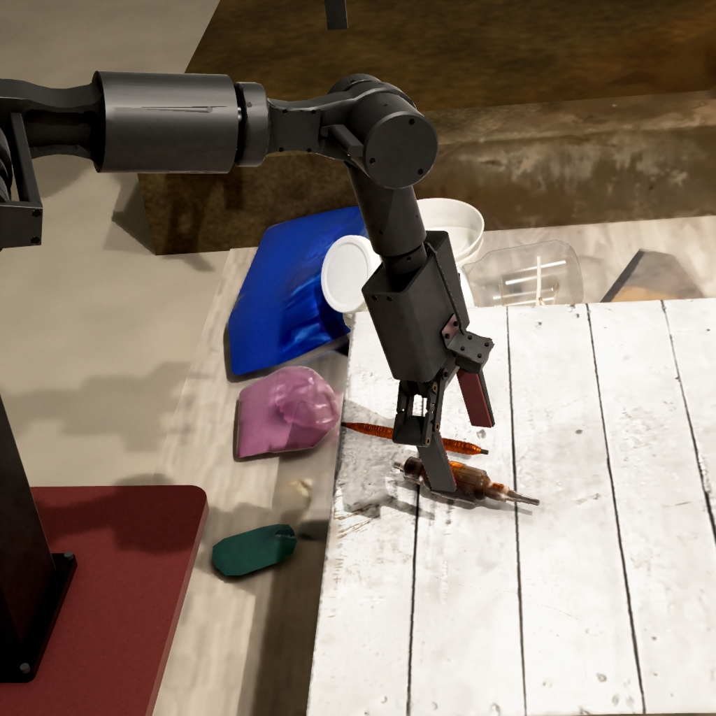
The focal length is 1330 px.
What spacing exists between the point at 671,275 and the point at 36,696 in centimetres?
115.3

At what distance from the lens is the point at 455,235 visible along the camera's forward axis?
83.65 inches

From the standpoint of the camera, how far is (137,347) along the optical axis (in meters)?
2.065

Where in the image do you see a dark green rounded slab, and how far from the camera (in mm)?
(263, 545), 1644 mm

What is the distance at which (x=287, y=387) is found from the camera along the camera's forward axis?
1827mm

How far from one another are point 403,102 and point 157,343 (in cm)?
115.9

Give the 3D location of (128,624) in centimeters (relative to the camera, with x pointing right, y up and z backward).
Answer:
(-26.4, -30.6, -152.6)

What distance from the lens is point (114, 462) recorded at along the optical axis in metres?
1.837

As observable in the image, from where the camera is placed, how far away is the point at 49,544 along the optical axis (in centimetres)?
165.2

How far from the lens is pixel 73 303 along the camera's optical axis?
2.192 meters

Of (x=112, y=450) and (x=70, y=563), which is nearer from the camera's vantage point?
(x=70, y=563)

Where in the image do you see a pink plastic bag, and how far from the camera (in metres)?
[299, 420], 1.788 metres

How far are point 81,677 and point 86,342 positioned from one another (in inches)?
29.21

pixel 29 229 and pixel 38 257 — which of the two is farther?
pixel 38 257

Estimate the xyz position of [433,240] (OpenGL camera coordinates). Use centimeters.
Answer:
(6.5, 10.0, -113.4)

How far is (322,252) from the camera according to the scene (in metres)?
2.070

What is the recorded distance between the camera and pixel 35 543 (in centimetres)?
152.8

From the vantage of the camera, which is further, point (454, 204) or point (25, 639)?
point (454, 204)

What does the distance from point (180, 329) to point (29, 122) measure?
118.6 cm
